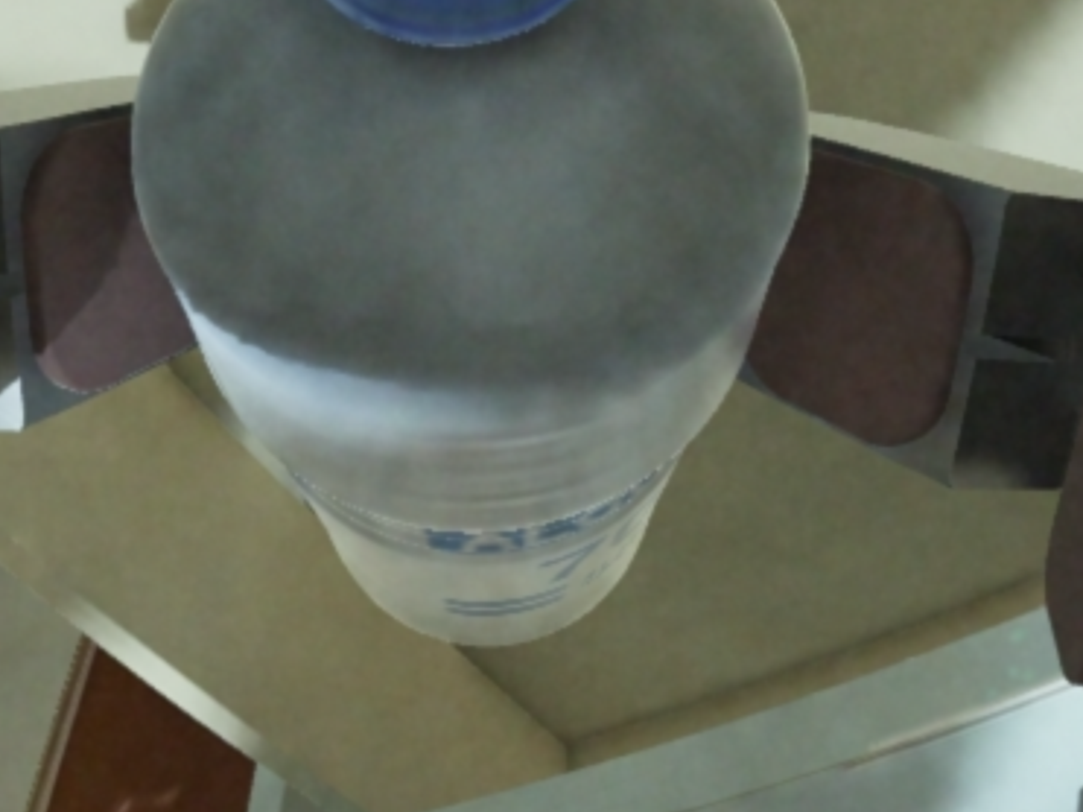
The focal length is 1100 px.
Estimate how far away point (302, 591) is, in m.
0.283
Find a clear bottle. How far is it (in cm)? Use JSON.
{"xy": [442, 427], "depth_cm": 9.0}
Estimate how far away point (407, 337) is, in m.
0.085
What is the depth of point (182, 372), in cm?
27.1
